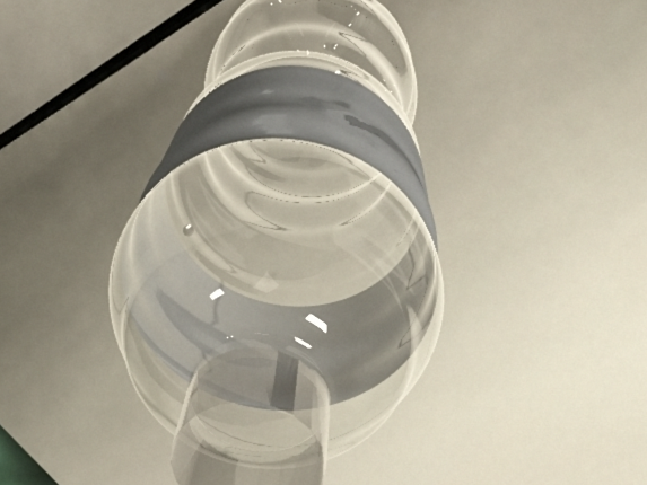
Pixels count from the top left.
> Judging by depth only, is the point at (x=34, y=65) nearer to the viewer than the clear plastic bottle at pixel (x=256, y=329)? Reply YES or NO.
NO
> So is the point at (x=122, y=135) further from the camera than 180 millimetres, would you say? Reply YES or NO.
YES
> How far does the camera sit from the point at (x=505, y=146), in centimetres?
38.1 centimetres
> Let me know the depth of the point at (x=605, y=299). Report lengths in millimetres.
411 millimetres
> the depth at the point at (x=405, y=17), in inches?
14.2 inches
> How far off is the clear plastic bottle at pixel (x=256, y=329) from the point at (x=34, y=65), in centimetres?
24.0 centimetres
